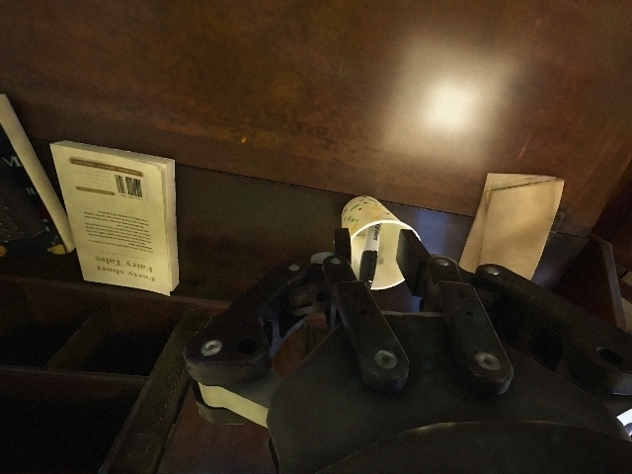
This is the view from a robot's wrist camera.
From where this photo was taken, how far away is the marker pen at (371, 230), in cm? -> 35.1 cm
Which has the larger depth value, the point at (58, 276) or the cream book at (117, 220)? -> The point at (58, 276)
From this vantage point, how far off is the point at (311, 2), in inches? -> 12.1 in
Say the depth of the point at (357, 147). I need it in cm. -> 36.5 cm
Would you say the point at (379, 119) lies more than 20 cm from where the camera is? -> Yes
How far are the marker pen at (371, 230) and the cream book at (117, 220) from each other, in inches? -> 13.0 in
